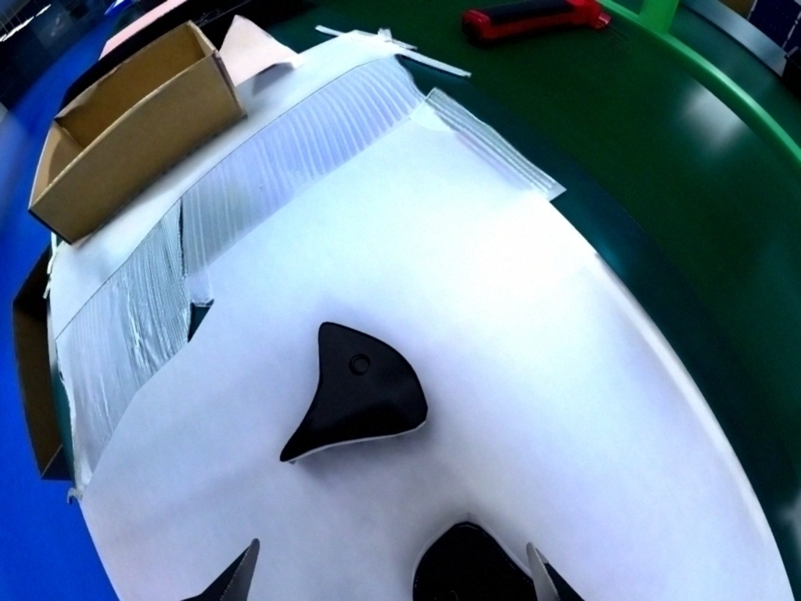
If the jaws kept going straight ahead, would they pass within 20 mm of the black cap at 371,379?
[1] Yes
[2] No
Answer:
2
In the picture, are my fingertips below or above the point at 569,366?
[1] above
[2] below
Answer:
2
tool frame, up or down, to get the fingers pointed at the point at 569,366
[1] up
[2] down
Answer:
1
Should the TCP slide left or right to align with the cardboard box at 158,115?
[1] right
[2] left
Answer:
2
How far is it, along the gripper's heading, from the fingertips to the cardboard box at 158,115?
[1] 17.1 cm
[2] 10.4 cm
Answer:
1
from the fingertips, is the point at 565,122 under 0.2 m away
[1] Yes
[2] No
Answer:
2
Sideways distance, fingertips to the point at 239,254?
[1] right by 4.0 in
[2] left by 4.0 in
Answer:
2
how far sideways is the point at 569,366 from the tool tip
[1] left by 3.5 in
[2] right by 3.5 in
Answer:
2
